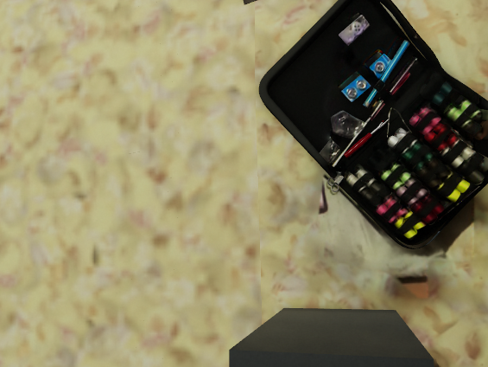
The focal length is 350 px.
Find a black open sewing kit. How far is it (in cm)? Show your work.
Pixel: (368, 82)
Edge pixels: (302, 36), (469, 201)
Apparent size = √((469 - 302)² + (201 - 36)²) = 235 px
Real size ≈ 27.7 cm
Depth = focal length · real size / apparent size = 350 · 27.7 / 235 = 41.3 cm
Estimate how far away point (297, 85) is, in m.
0.442
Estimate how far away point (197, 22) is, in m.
0.480
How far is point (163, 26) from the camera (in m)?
0.489
